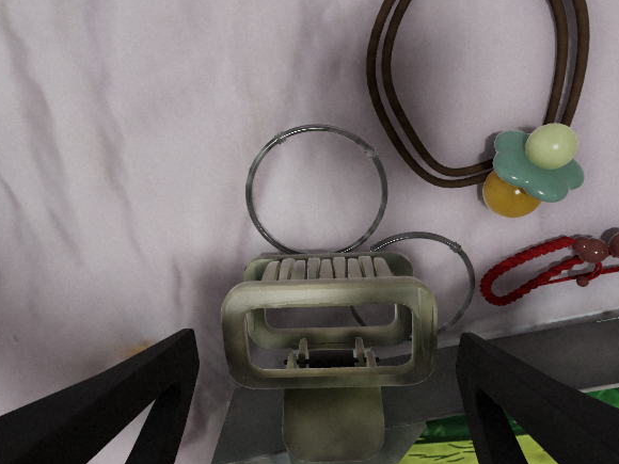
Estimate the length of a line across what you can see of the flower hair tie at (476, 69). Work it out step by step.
Real size ≈ 6.0 cm
Edges: (366, 65), (585, 73)
Size in pixels = √((585 − 366)² + (73 − 65)²) = 219 px
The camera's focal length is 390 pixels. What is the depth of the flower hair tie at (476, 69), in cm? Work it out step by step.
Depth = focal length × real size / size in pixels = 390 × 6.0 / 219 = 10.7 cm
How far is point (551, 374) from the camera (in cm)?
12.2
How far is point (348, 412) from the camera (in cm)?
10.9
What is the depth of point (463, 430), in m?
0.158
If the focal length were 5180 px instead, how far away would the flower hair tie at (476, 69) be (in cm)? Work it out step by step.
Depth = focal length × real size / size in pixels = 5180 × 6.0 / 219 = 141.9 cm
